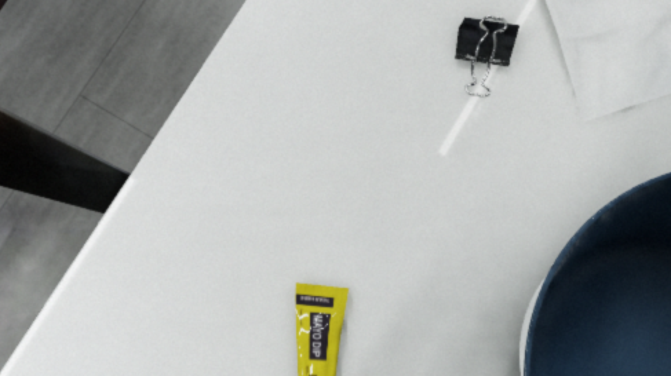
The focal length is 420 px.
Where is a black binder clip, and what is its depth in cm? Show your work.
Pixel: (484, 48)
Endpoints: (456, 48), (509, 62)
Apparent span = sqrt((509 - 456)^2 + (62 - 48)^2) = 55 px
Actual span: about 3.1 cm
Depth = focal length * actual span / apparent span = 420 * 3.1 / 55 = 23.7 cm
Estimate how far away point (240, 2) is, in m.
1.151
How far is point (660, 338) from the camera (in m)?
0.221
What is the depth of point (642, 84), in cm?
24.0
